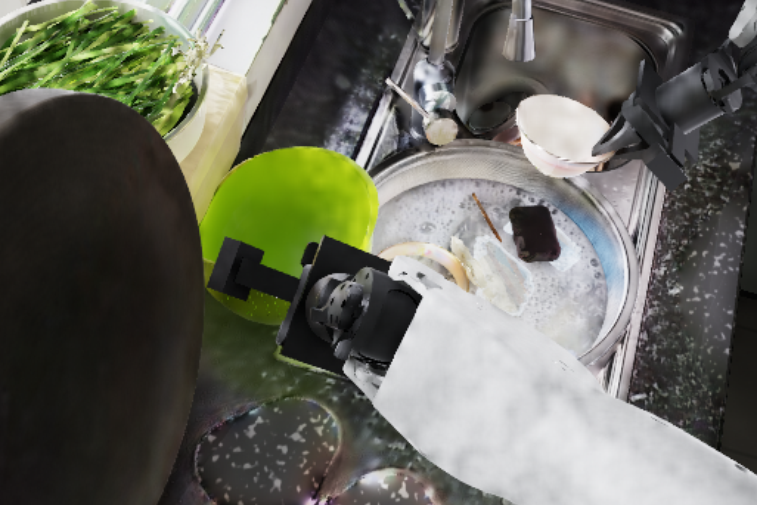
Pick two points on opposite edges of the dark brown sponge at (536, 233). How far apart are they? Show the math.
True size ~ 5.4 cm
Edge pixels: (512, 237), (556, 230)
Apparent size = sqrt((556 - 512)**2 + (237 - 230)**2) = 45 px
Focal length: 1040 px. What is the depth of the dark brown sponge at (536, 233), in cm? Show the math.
Distance from the camera = focal length * true size / apparent size = 1040 * 5.4 / 45 = 124.8 cm
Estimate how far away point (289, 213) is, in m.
1.146
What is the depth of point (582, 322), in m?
1.196
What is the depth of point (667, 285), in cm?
118.9
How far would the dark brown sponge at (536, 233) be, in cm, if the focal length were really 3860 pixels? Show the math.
Distance from the camera = focal length * true size / apparent size = 3860 * 5.4 / 45 = 463.2 cm
